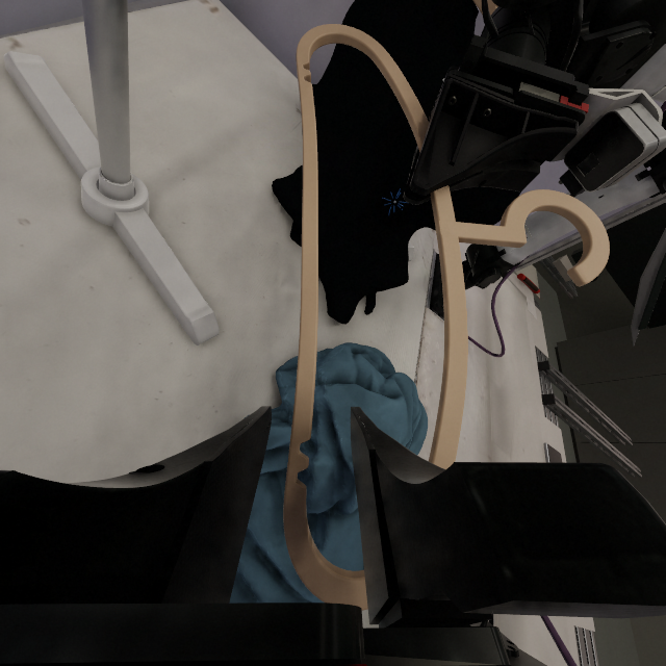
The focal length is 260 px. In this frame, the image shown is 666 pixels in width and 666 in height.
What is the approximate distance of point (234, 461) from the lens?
0.293 ft

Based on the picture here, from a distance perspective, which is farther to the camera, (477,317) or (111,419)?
(477,317)

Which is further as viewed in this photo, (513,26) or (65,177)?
(65,177)

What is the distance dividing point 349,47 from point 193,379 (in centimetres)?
58.7

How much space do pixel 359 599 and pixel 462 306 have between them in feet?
0.547

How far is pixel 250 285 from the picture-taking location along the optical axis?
36.6cm

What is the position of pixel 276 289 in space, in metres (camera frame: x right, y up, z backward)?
(-0.085, 0.064, -0.388)

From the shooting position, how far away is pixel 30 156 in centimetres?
27.5

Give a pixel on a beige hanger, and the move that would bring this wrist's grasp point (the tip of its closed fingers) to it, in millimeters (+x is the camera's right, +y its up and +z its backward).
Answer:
(297, 529), offset (-4, -59, 7)

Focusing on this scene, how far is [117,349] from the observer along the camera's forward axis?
0.262m

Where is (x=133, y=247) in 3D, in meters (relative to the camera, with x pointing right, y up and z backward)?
(-0.221, 0.095, -0.288)

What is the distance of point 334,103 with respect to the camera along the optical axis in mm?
474

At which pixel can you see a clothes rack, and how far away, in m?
(108, 47), 0.180 m

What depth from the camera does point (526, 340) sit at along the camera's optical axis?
2.740 ft

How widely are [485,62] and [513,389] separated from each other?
0.706m

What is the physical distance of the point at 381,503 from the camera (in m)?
0.071

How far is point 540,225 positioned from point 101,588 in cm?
60.6

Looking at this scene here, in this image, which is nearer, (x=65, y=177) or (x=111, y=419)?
(x=111, y=419)

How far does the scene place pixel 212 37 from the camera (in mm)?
492
